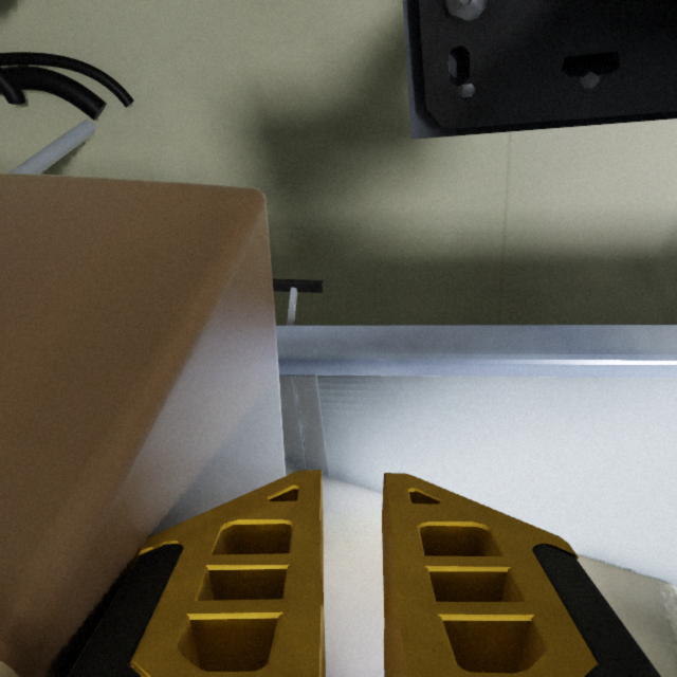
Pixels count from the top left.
[request] I wonder if the spot at pixel <531, 239> is further away from the camera than the spot at pixel <189, 364>.
[reply] Yep.
[request] Camera-to-spot at pixel <285, 389> range (centimeters)?
[reply] 28.0
[request] What is the depth value of the spot at pixel <253, 313> (centimeters)?
[reply] 16.0
